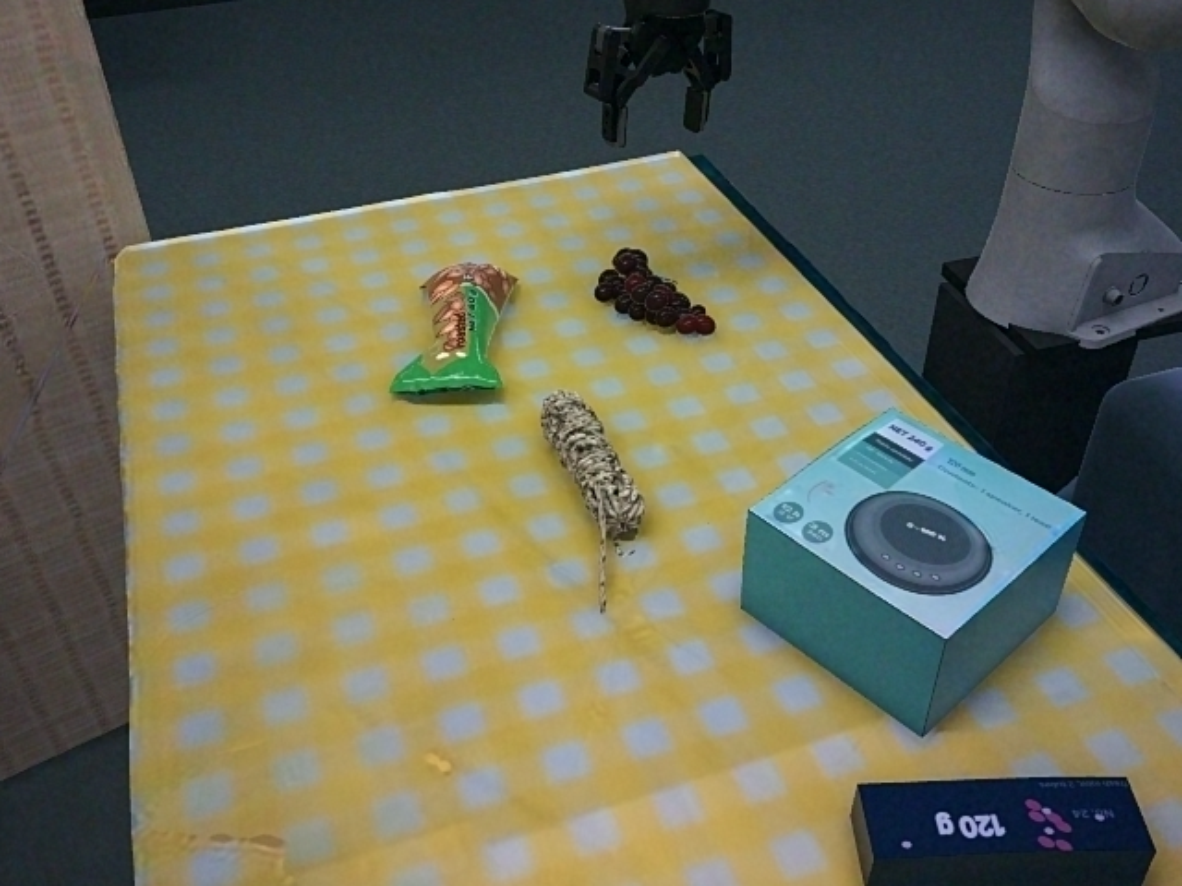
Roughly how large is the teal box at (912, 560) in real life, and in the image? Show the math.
Real size: about 19.3 cm
Edges: (794, 475), (1024, 640)
Apparent size = sqrt((1024 - 794)^2 + (640 - 475)^2) = 283 px
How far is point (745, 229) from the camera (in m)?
1.284
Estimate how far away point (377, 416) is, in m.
1.029
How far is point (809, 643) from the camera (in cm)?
78.9
